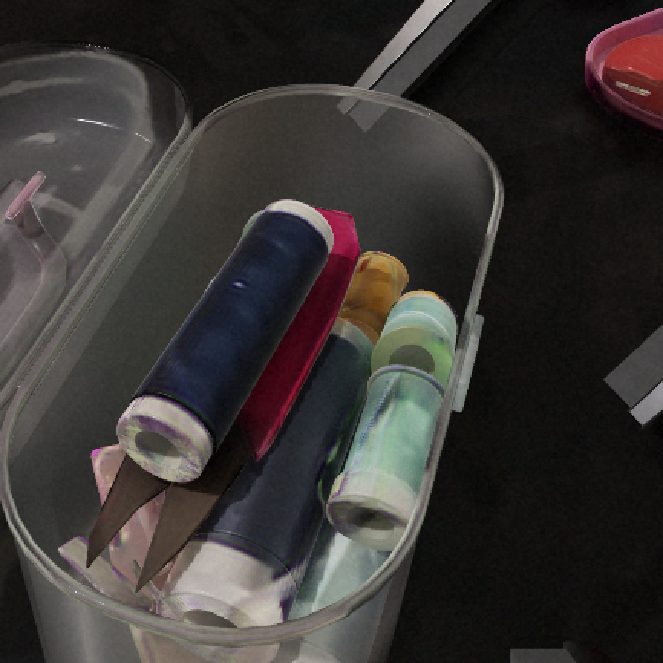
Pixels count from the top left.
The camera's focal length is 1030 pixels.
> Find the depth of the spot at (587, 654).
14.8 cm
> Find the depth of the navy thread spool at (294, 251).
19.6 cm
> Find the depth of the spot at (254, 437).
18.5 cm
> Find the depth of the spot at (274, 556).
17.6 cm
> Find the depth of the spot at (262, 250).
19.3 cm
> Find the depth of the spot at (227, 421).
17.5 cm
